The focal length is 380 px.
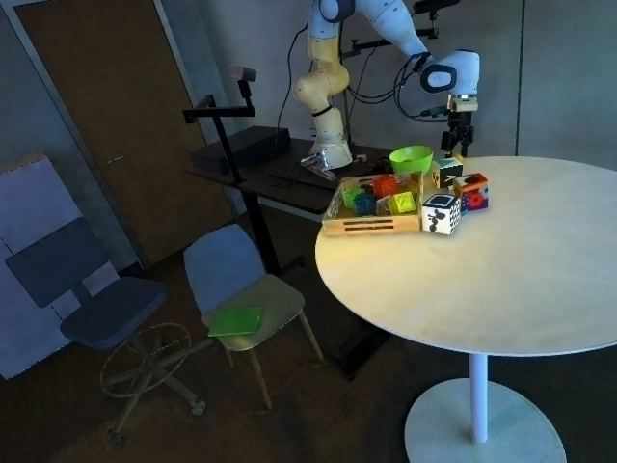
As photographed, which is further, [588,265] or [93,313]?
[93,313]

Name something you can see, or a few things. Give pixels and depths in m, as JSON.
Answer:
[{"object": "green folder", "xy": [243, 320], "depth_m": 1.875}, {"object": "green bowl", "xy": [423, 163], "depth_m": 1.297}, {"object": "swivel chair", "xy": [73, 260], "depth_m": 1.947}]

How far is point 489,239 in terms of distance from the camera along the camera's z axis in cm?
97.2

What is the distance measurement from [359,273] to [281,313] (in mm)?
981

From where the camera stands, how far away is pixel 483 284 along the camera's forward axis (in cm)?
84.2

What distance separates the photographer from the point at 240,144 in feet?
6.941

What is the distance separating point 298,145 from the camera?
2.168 meters

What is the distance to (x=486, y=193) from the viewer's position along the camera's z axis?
42.07 inches

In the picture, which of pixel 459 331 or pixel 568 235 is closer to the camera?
pixel 459 331

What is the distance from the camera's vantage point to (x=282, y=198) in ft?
5.161

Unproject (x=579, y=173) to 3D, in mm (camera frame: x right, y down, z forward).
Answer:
(814, -175, 1145)

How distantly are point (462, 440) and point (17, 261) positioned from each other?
2087 mm

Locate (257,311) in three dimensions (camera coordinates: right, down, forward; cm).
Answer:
(-25.4, 39.9, 191.3)

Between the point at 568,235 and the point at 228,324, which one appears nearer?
the point at 568,235

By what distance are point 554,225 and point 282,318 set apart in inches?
48.55

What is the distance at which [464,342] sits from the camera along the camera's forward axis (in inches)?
28.42

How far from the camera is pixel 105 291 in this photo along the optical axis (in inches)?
80.94

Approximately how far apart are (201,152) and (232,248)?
0.571 metres
